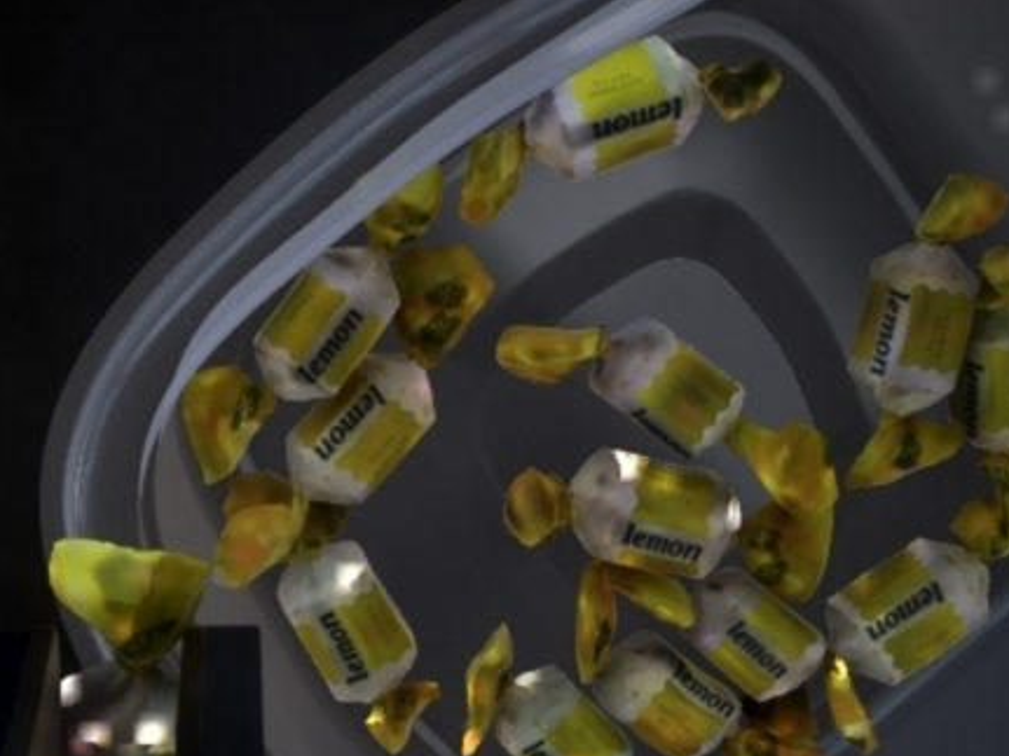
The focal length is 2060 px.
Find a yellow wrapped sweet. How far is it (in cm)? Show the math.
Pixel: (354, 605)
Edge pixels: (309, 651), (395, 604)
Size in the image = sqrt((395 - 309)**2 + (651 - 604)**2) = 98 px
True size ~ 1.5 cm
Distance = focal length * true size / size in the image = 2060 * 1.5 / 98 = 31.5 cm
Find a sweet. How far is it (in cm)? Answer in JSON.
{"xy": [663, 92], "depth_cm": 29.8}
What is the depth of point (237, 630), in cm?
18.2
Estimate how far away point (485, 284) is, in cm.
31.4
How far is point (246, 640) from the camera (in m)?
0.18
